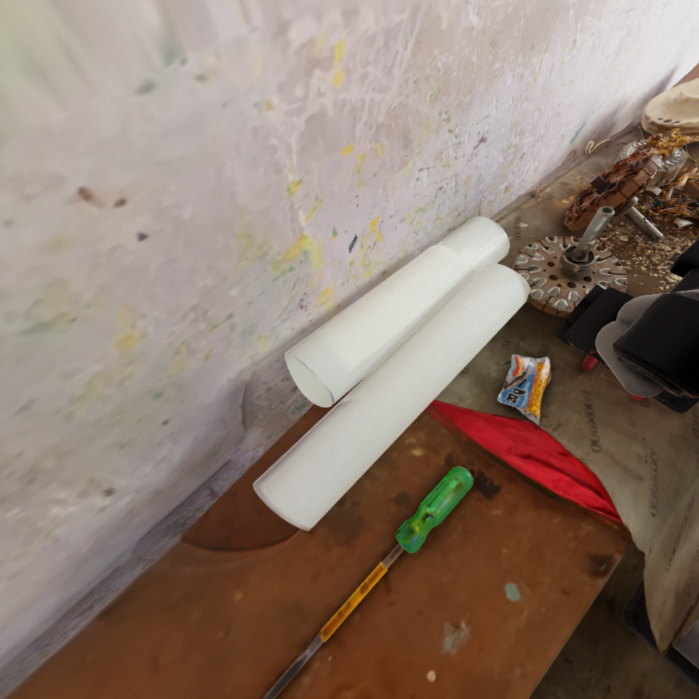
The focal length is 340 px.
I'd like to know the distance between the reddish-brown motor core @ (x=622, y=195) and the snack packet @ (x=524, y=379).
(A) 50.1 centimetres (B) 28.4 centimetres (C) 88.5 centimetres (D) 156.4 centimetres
B
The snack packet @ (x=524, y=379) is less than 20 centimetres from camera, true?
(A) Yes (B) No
B
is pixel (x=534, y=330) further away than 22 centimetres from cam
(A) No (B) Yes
B
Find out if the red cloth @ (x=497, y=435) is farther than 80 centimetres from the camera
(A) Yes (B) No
B
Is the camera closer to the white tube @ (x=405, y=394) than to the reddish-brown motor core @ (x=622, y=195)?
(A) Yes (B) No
A
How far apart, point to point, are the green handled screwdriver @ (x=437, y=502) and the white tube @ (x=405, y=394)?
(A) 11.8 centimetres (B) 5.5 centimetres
A
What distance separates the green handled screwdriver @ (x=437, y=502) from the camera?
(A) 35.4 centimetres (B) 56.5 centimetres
A
